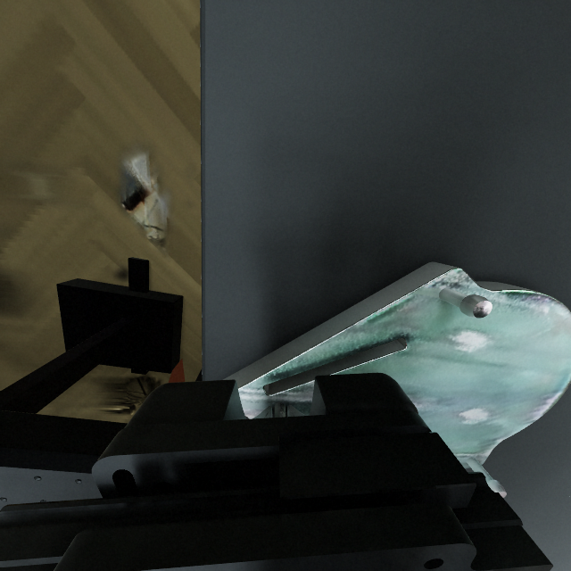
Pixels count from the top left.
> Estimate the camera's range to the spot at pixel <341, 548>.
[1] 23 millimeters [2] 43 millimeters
1
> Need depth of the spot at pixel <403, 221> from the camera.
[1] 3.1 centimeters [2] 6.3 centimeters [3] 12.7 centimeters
3
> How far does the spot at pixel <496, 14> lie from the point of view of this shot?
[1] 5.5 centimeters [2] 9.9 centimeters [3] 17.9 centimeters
2
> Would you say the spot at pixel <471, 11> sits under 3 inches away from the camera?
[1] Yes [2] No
2
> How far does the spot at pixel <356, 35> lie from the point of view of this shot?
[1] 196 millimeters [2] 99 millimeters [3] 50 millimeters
2
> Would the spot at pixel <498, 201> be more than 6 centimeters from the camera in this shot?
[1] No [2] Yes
2
